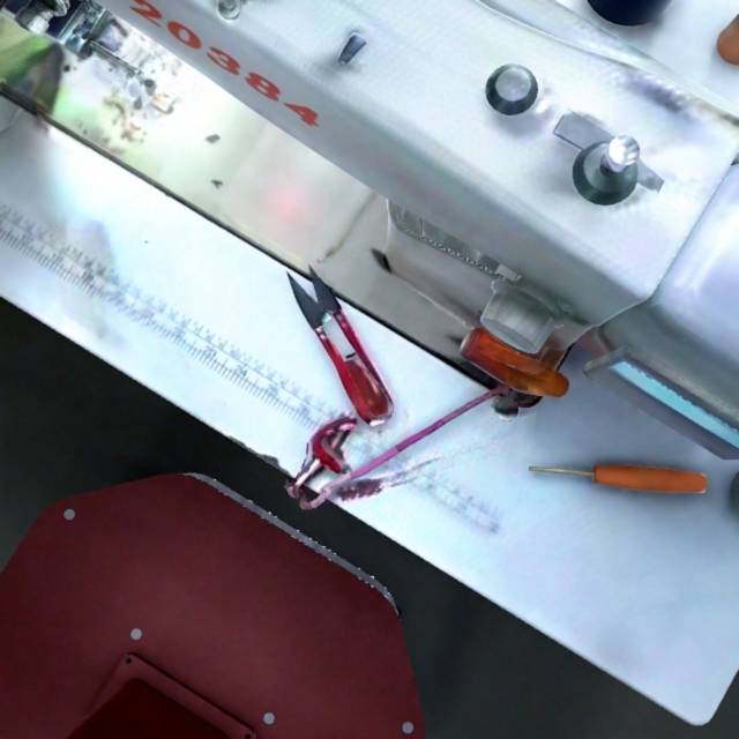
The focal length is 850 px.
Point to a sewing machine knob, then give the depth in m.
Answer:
(535, 308), 0.444 m

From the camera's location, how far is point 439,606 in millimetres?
1270

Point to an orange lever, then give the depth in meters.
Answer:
(524, 373), 0.529 meters

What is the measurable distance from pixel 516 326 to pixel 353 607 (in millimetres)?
606

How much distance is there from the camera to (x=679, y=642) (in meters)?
0.57

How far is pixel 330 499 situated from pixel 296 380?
0.278ft

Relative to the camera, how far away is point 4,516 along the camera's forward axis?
1.28 m

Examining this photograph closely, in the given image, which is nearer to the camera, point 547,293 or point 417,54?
point 417,54

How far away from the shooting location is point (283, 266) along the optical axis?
594 mm

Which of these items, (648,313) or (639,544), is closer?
(648,313)

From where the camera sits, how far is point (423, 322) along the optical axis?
0.59 meters

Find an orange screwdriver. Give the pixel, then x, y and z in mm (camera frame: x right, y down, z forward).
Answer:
(669, 480), at (200, 74, 563)

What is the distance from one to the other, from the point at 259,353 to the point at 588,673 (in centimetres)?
91.4

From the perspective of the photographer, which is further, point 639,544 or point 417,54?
point 639,544

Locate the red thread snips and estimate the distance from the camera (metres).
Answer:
[366,397], 0.578 metres

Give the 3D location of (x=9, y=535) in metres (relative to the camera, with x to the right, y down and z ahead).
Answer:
(-0.542, 0.250, 1.274)

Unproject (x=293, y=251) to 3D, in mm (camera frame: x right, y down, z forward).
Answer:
(-53, -83, 594)

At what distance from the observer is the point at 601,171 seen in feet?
1.22

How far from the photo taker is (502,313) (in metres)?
0.45

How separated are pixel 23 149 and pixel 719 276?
475 millimetres

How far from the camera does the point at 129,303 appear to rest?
589 mm

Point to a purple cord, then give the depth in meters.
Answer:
(291, 490), 0.575 meters
